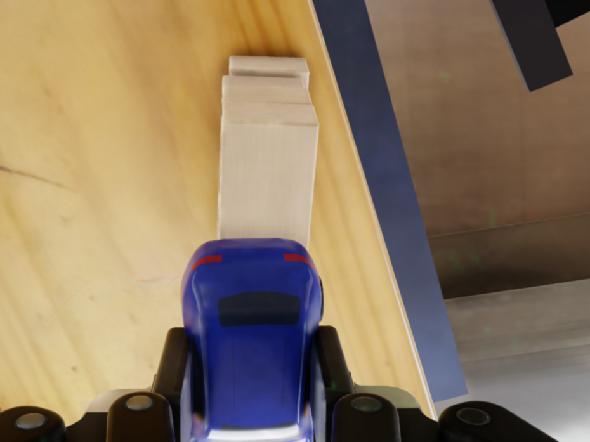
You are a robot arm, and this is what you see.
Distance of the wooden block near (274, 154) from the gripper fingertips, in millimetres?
My estimate: 53mm.
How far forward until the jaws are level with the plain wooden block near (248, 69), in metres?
Something like 0.06m.
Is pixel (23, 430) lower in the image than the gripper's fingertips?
Yes.
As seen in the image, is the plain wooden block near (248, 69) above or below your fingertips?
The plain wooden block near (248, 69) appears above the fingertips in the image.
